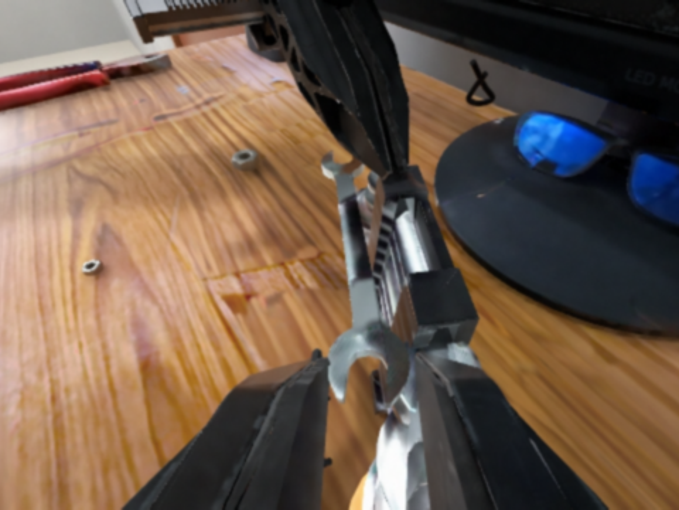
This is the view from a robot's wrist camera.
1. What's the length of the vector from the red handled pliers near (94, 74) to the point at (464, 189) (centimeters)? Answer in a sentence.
It comes to 40.2 cm.
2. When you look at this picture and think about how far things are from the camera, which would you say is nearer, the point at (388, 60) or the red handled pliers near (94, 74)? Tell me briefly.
the point at (388, 60)
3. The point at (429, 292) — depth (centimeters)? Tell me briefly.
Maybe 8.0 cm.
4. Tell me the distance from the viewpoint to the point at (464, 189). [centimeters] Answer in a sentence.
It's 19.8 cm away.
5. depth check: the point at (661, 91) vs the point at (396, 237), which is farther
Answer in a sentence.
The point at (661, 91) is further.
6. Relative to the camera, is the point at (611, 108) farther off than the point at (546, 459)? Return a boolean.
True
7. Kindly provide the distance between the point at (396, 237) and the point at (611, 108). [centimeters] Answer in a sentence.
That's roughly 20.5 cm.
